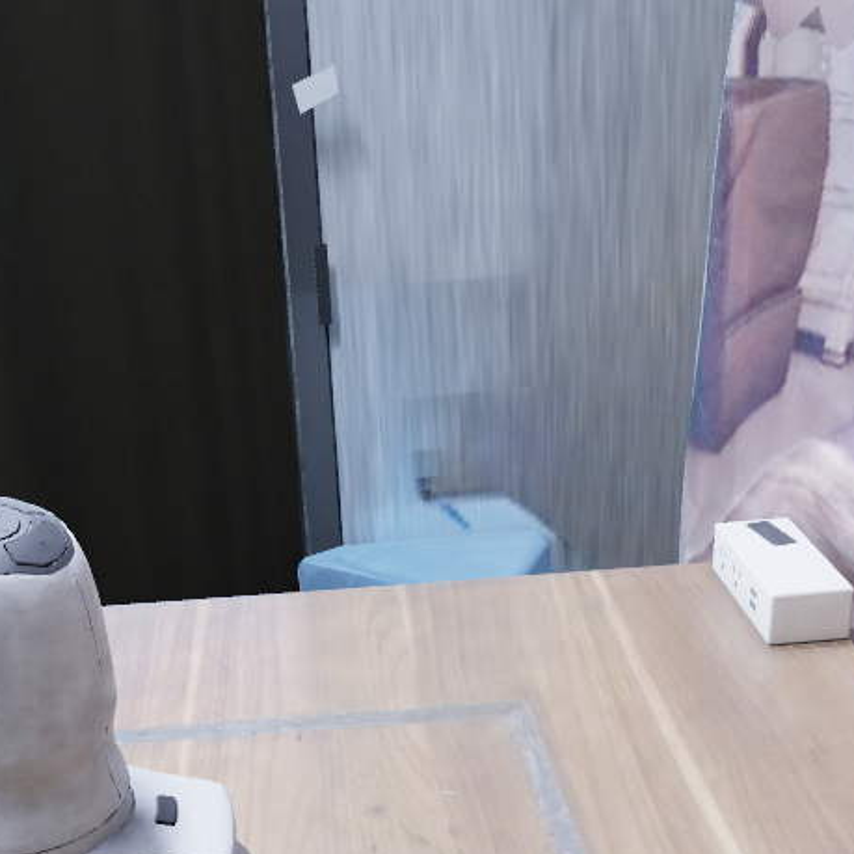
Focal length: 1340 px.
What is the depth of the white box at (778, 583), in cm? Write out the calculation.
Real size ≈ 7.8 cm
Opposite edges: (742, 610), (821, 552)
Apparent size = sqrt((821 - 742)^2 + (610 - 552)^2) = 98 px
Distance = focal length * real size / apparent size = 1340 * 7.8 / 98 = 106.7 cm
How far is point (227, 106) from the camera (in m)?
2.018
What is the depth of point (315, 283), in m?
2.164
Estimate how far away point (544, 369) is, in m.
2.272
